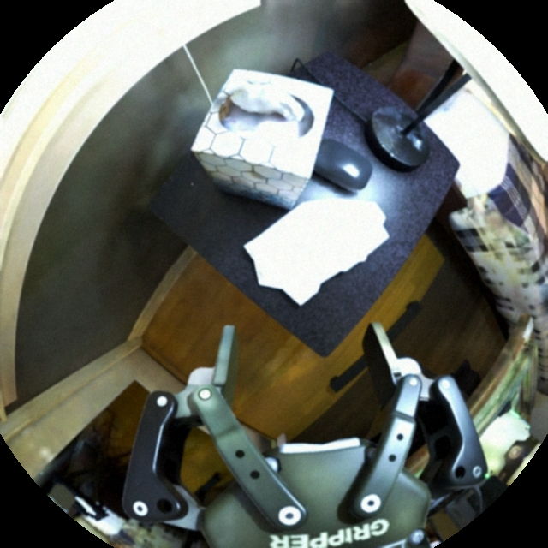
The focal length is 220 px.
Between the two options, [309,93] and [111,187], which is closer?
[309,93]

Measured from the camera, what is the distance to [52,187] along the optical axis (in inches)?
6.56

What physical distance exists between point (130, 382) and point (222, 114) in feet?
3.311

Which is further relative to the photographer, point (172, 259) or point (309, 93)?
point (172, 259)

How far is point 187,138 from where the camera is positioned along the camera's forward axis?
0.382 metres

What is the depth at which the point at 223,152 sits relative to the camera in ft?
0.540

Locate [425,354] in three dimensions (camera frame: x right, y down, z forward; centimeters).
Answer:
(89.8, 47.8, 101.2)

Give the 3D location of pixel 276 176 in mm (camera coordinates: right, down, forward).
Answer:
(2, -89, 186)

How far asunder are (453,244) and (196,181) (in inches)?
40.76

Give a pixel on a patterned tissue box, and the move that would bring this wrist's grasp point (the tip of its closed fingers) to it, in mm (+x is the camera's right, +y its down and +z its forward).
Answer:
[256, 138], offset (-34, -157, 47)

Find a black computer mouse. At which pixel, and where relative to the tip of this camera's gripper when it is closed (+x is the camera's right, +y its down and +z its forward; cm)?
(340,159), offset (7.3, -18.7, 13.1)

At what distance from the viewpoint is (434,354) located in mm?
1014

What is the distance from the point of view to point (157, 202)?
291 millimetres

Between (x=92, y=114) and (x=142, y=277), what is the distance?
599 mm

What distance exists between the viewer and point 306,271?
28.8 centimetres

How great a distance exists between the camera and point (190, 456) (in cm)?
60.2

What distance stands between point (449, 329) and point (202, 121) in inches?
60.68

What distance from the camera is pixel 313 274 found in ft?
0.941

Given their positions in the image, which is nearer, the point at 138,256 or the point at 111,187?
the point at 111,187
